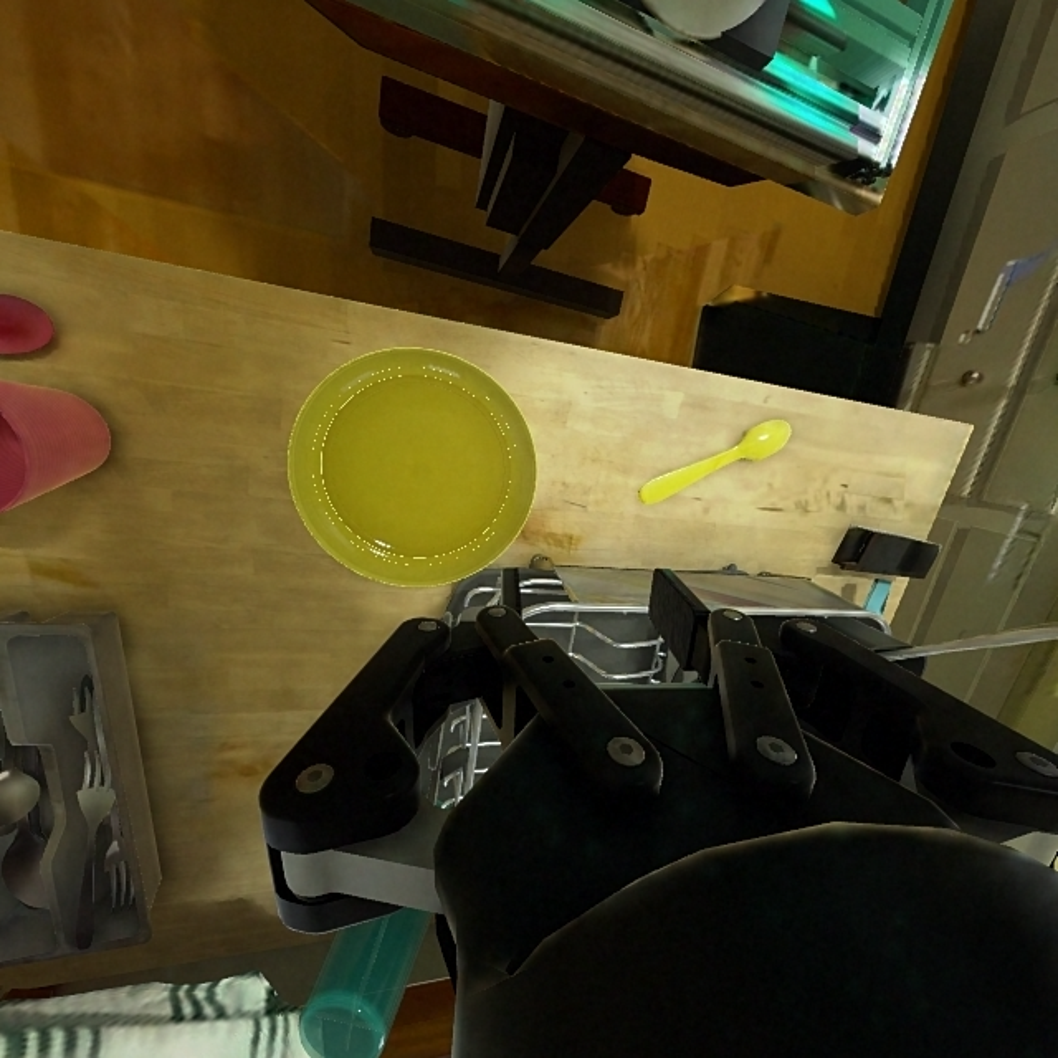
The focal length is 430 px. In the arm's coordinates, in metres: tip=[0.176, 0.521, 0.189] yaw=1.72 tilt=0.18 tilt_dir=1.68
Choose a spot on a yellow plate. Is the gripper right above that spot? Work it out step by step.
Yellow plate: at (419, 447)
Spot straight below the gripper: (497, 480)
Offset right in the image: about -0.064 m
Offset up in the image: about 0.028 m
Image right, in the arm's axes = (cos(yaw), sin(yaw)) = (cos(1.72), sin(1.72)) = (-0.149, 0.989)
Image up, in the arm's axes = (-sin(yaw), cos(yaw)) = (-0.989, -0.149)
Move = offset right * image right + offset up * image up = -0.064 * (-0.149, 0.989) + 0.028 * (-0.989, -0.149) = (-0.018, -0.067) m
Goal = tip + move = (0.176, 0.521) + (-0.018, -0.067) = (0.158, 0.454) m
Length of the move = sqrt((-0.018)^2 + (-0.067)^2) = 0.069 m
Lined up (within 0.02 m)? 0.069 >= 0.02, so no
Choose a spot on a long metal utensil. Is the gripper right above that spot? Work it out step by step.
Long metal utensil: at (1032, 635)
Spot straight below the gripper: (497, 480)
Offset right in the image: about 0.281 m
Offset up in the image: about -0.048 m
Image right, in the arm's axes = (cos(yaw), sin(yaw)) = (cos(1.72), sin(1.72)) = (-0.149, 0.989)
Image up, in the arm's axes = (-sin(yaw), cos(yaw)) = (-0.989, -0.149)
Move = offset right * image right + offset up * image up = 0.281 * (-0.149, 0.989) + (-0.048) * (-0.989, -0.149) = (0.006, 0.285) m
Goal = tip + move = (0.176, 0.521) + (0.006, 0.285) = (0.182, 0.806) m
Length of the move = sqrt(0.006^2 + 0.285^2) = 0.285 m
Lined up (within 0.02 m)? 0.285 >= 0.02, so no
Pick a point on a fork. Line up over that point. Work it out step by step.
Fork: at (95, 807)
Spot straight below the gripper: (497, 480)
Offset right in the image: about -0.317 m
Offset up in the image: about -0.252 m
Image right, in the arm's axes = (cos(yaw), sin(yaw)) = (cos(1.72), sin(1.72)) = (-0.149, 0.989)
Image up, in the arm's axes = (-sin(yaw), cos(yaw)) = (-0.989, -0.149)
Move = offset right * image right + offset up * image up = -0.317 * (-0.149, 0.989) + (-0.252) * (-0.989, -0.149) = (0.296, -0.276) m
Goal = tip + move = (0.176, 0.521) + (0.296, -0.276) = (0.472, 0.245) m
Length of the move = sqrt(0.296^2 + (-0.276)^2) = 0.405 m
Lined up to begin with (within 0.02 m)? 0.405 >= 0.02, so no
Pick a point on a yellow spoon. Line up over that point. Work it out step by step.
Yellow spoon: at (762, 438)
Spot straight below the gripper: (497, 480)
Offset right in the image: about 0.248 m
Offset up in the image: about 0.042 m
Image right, in the arm's axes = (cos(yaw), sin(yaw)) = (cos(1.72), sin(1.72)) = (-0.149, 0.989)
Image up, in the arm's axes = (-sin(yaw), cos(yaw)) = (-0.989, -0.149)
Move = offset right * image right + offset up * image up = 0.248 * (-0.149, 0.989) + 0.042 * (-0.989, -0.149) = (-0.078, 0.239) m
Goal = tip + move = (0.176, 0.521) + (-0.078, 0.239) = (0.098, 0.760) m
Length of the move = sqrt((-0.078)^2 + 0.239^2) = 0.251 m
Lined up to begin with (within 0.02 m)? 0.251 >= 0.02, so no
